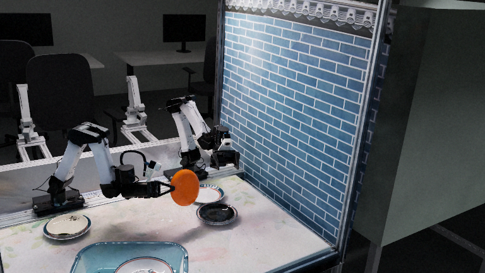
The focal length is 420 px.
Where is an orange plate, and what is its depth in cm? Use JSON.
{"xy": [187, 186], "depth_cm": 174.4}
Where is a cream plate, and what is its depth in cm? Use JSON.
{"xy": [79, 222], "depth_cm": 170.8}
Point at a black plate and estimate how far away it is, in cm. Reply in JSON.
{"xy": [215, 213], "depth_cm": 184.2}
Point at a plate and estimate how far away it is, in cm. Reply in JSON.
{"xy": [45, 230], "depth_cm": 163.7}
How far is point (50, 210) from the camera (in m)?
1.760
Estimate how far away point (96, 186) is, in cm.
201.7
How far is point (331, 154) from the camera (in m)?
1.697
